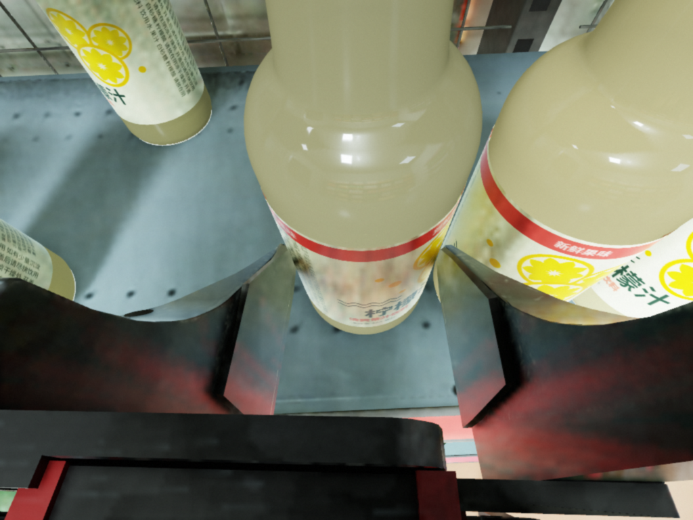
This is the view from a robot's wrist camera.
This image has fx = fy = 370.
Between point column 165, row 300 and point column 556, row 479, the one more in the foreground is point column 556, row 479.
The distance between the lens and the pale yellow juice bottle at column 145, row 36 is 20.6 centimeters.
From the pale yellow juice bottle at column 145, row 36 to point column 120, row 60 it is 2.0 centimeters.
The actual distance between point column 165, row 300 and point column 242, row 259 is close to 5.1 centimeters.
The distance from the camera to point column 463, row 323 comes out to 11.0 centimeters.
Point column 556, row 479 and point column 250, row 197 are 22.7 centimeters apart.
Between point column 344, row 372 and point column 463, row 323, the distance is 10.4 centimeters.
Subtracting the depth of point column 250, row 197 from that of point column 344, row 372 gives -5.4 centimeters.
